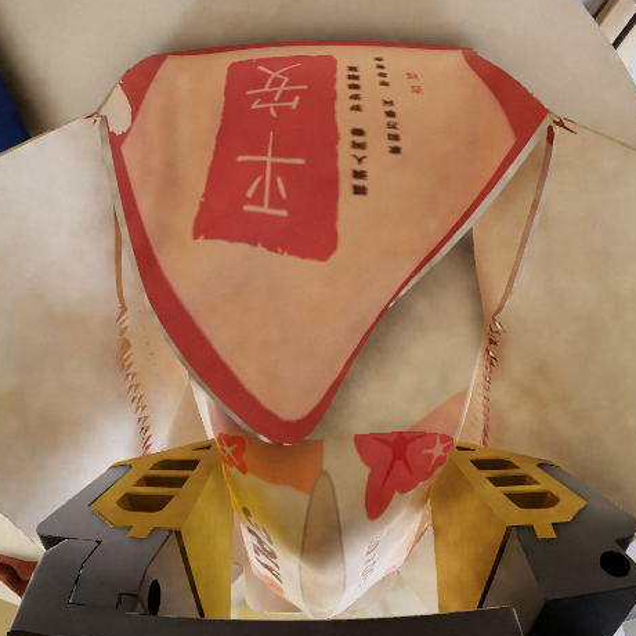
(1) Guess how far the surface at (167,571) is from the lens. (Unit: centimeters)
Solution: 7 cm
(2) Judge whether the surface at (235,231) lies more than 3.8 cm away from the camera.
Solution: yes
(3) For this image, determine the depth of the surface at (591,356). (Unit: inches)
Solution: 4 in
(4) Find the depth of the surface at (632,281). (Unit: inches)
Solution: 3 in
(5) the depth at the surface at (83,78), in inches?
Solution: 5 in
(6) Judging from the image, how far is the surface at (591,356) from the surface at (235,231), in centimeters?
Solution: 7 cm
